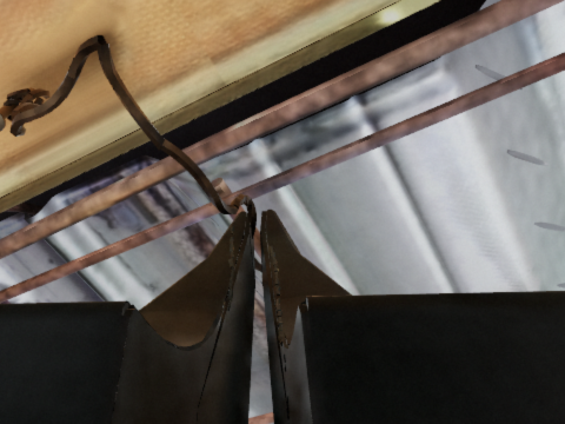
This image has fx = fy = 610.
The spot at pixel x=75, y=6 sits 6 in from the camera.
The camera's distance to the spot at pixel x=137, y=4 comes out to 6 in.
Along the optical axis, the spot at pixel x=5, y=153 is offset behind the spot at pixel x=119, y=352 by 5 in.
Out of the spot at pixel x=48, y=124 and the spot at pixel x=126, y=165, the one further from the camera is the spot at pixel x=126, y=165.
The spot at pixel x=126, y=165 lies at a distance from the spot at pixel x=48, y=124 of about 7 in.
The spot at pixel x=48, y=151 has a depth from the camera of 7 in.
